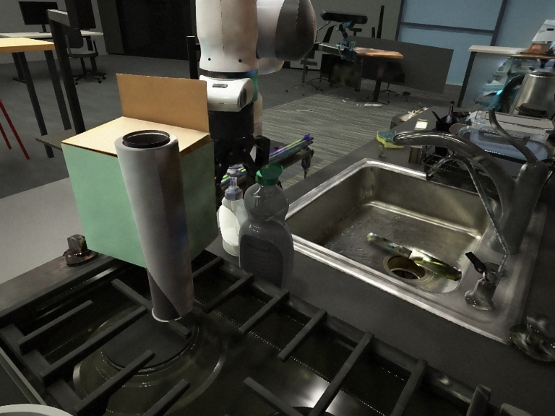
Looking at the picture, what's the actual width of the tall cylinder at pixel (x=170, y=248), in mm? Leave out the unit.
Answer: 48
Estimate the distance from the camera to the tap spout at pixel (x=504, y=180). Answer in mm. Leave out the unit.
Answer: 685
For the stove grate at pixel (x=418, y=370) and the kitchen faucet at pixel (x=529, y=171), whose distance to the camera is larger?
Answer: kitchen faucet
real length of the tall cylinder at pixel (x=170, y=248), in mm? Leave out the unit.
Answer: 209
